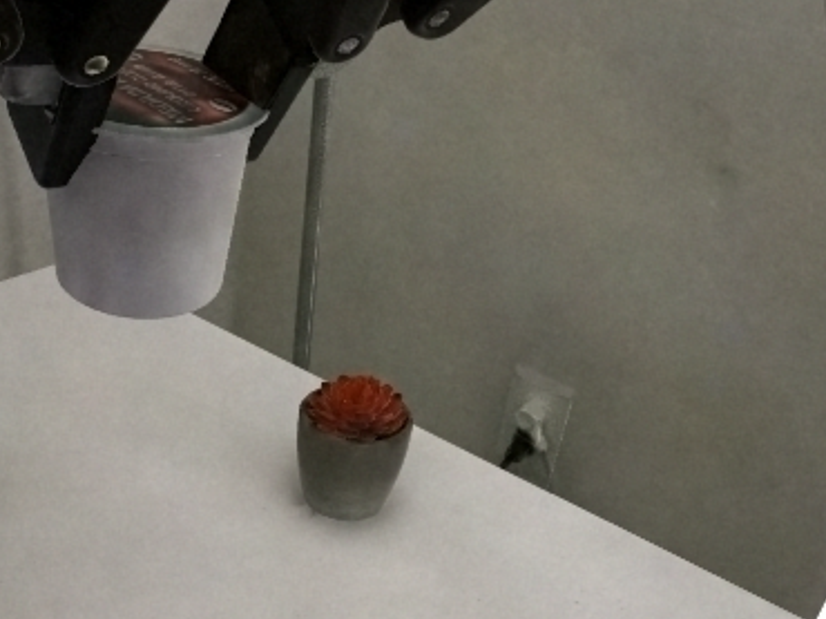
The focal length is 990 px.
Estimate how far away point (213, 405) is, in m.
0.619
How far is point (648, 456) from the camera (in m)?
0.983
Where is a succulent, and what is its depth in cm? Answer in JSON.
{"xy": [331, 441], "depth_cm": 50.4}
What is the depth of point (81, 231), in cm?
19.9
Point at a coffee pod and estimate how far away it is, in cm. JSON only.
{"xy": [141, 186], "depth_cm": 18.9}
